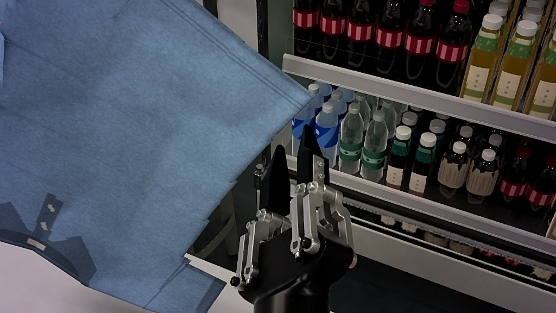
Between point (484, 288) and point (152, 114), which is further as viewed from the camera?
point (484, 288)

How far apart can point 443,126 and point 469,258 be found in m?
0.340

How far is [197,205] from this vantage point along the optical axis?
610 millimetres

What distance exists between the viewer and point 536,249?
1.435 m

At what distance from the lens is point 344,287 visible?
1.760 m

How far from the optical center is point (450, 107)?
1.339m

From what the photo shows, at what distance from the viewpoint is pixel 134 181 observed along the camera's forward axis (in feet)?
1.990

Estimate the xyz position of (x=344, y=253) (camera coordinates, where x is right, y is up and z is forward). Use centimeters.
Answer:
(4.1, -6.0, 35.5)

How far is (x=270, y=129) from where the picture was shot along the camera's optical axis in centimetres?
52.4

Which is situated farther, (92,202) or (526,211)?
(526,211)

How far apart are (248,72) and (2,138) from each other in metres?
0.289

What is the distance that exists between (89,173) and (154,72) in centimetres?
16.6

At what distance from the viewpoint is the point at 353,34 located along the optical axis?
53.72 inches

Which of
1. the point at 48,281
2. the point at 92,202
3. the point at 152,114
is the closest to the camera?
the point at 152,114

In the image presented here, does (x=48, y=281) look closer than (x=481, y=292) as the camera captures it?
Yes

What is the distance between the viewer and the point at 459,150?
1422mm

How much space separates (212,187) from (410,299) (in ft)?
4.235

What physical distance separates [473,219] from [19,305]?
3.563 ft

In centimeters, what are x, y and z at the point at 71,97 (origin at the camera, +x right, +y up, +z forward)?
(-19.6, 5.6, 54.7)

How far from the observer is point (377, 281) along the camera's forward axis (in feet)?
5.769

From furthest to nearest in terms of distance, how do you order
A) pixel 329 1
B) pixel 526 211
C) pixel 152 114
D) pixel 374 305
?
1. pixel 374 305
2. pixel 526 211
3. pixel 329 1
4. pixel 152 114

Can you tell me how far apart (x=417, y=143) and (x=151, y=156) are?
117.2 centimetres

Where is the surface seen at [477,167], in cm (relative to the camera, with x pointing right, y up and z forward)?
(49.1, -2.7, 142.0)
